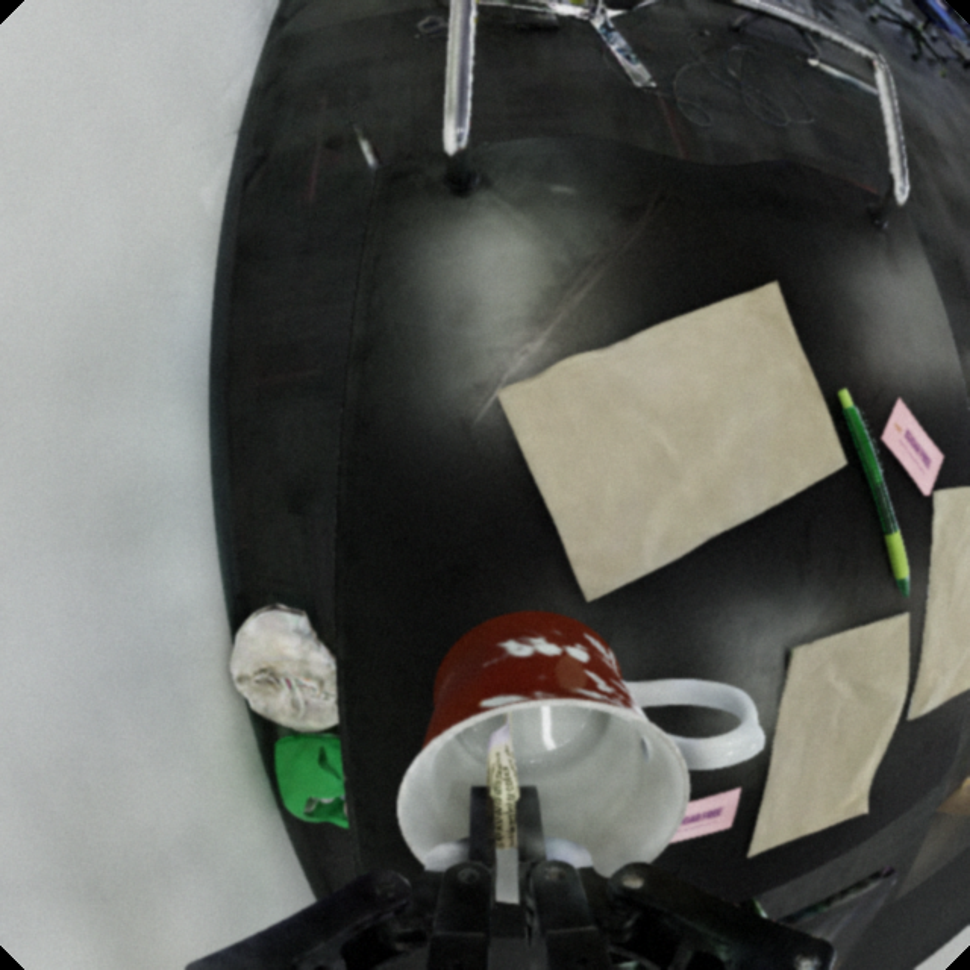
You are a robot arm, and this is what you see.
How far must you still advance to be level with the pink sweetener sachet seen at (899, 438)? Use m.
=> 0.072 m.
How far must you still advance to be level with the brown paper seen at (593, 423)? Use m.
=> 0.079 m.
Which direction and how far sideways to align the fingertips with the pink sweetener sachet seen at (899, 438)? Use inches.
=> 9.6 in right.
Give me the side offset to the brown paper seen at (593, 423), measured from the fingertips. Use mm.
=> 43 mm right.
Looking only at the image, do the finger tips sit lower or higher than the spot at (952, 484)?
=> Lower.
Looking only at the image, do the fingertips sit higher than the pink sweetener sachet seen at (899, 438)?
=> No.
